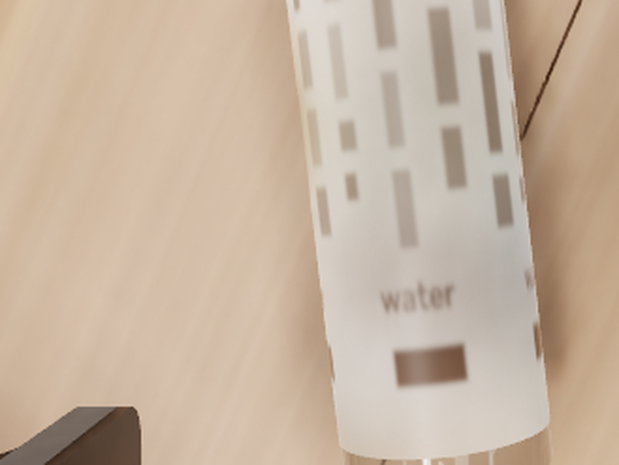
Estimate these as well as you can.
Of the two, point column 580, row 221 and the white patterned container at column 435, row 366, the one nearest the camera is the white patterned container at column 435, row 366.
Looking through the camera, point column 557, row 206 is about 24.4 cm away.
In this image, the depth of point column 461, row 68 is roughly 19.9 cm.
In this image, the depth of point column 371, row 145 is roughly 20.0 cm.
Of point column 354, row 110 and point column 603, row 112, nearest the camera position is point column 354, row 110.
